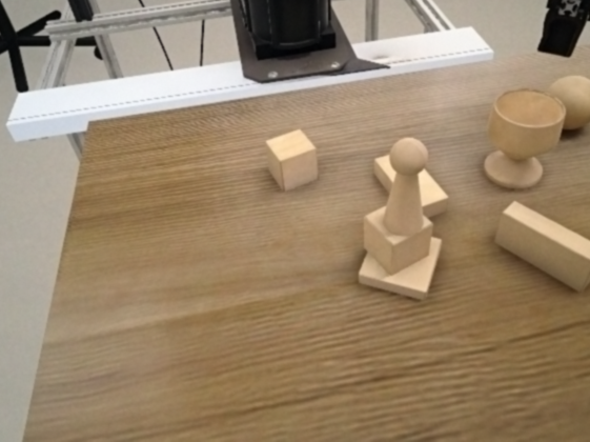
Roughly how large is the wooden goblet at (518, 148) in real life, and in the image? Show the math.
Real size ≈ 7.2 cm
Opposite edges: (509, 188), (534, 89)
Size in pixels = √((534 - 509)² + (188 - 89)²) = 102 px
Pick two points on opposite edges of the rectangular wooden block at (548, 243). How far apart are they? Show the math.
Real size ≈ 3.1 cm
Opposite edges: (536, 266), (558, 224)
Size in pixels = √((558 - 536)² + (266 - 224)²) = 47 px
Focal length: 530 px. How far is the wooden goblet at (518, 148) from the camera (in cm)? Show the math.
Distance = focal length · real size / size in pixels = 530 · 7.2 / 102 = 37.4 cm
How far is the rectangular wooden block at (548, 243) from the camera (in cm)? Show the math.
Distance = focal length · real size / size in pixels = 530 · 3.1 / 47 = 35.0 cm
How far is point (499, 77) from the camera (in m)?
0.495
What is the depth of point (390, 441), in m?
0.267
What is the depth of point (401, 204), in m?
0.299
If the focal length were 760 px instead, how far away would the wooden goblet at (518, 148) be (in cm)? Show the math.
Distance = focal length · real size / size in pixels = 760 · 7.2 / 102 = 53.6 cm
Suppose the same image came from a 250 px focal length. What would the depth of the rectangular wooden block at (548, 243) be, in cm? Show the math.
Distance = focal length · real size / size in pixels = 250 · 3.1 / 47 = 16.5 cm
